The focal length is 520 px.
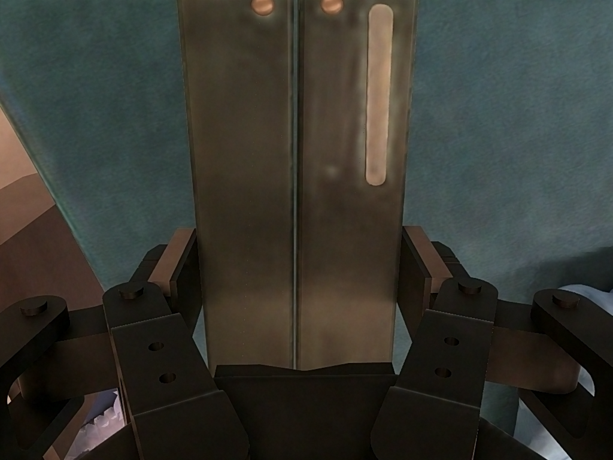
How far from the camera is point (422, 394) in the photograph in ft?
0.233

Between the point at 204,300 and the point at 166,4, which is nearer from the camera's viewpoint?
the point at 204,300

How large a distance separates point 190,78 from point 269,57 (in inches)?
0.79

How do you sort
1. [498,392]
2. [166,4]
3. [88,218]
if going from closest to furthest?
[166,4] → [88,218] → [498,392]

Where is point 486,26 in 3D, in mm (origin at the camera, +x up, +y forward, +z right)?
(97, 248, 86)

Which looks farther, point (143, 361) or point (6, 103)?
point (6, 103)

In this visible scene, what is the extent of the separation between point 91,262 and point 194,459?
0.252 meters

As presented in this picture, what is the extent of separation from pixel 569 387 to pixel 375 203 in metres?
0.063

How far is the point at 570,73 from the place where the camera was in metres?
0.257

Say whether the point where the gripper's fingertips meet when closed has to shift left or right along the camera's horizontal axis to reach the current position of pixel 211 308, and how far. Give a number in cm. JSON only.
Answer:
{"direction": "left", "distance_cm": 2.6}

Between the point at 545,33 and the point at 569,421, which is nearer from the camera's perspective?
the point at 569,421

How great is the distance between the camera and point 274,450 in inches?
2.84

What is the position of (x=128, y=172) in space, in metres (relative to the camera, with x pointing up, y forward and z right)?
(0.030, 0.270, -0.092)

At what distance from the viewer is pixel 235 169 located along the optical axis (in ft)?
0.449

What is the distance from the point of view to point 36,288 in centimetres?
36.2

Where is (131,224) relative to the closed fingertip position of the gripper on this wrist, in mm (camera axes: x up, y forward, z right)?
(12, 124, -92)

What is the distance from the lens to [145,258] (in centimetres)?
14.1

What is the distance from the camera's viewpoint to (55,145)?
0.867ft

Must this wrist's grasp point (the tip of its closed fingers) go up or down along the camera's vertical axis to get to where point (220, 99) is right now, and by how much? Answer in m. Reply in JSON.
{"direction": "up", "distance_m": 0.042}

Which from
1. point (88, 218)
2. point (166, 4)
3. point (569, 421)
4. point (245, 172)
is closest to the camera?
point (569, 421)

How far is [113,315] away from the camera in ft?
0.340

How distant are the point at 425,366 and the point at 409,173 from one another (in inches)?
8.01

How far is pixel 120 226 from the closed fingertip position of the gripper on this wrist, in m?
0.159

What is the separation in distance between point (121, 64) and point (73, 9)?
1.23 inches

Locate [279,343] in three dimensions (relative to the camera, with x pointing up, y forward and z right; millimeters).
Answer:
(-34, 158, -8)

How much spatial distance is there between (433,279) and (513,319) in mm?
19

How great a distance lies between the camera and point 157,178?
0.272 meters
